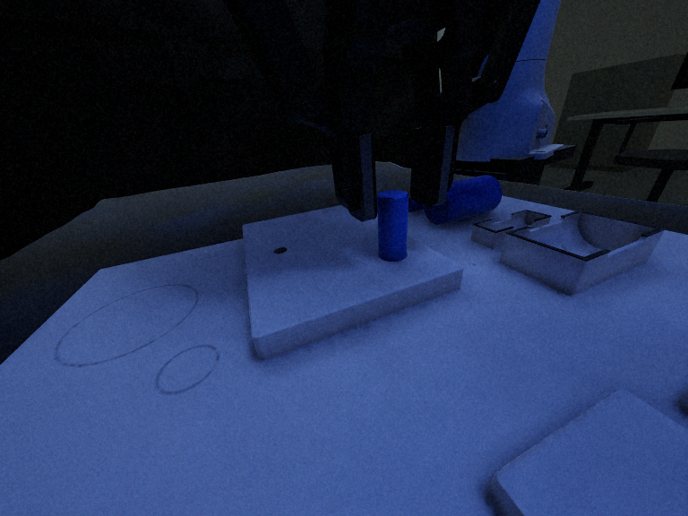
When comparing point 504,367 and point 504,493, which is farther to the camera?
point 504,367

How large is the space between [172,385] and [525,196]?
35.7 cm

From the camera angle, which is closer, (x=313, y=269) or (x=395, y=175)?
(x=313, y=269)

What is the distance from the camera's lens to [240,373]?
9.6 centimetres

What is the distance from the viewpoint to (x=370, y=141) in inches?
3.90

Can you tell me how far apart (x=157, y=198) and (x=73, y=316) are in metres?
0.424

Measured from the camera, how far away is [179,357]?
0.105 m

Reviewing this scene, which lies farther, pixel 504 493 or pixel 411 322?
pixel 411 322

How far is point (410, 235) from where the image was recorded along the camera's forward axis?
7.79 inches

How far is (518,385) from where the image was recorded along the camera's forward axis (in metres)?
0.082

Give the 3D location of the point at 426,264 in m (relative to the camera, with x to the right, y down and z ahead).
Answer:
(0.044, 0.004, 0.129)

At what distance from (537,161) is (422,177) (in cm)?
42.4

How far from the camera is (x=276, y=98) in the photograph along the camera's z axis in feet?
0.319

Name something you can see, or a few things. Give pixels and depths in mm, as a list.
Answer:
- blue peg [389,230]: 127 mm

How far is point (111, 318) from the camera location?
135mm

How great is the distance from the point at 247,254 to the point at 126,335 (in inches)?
2.83

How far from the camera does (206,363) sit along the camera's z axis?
0.333 feet

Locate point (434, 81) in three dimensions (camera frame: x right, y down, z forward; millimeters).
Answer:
(44, -85, 118)
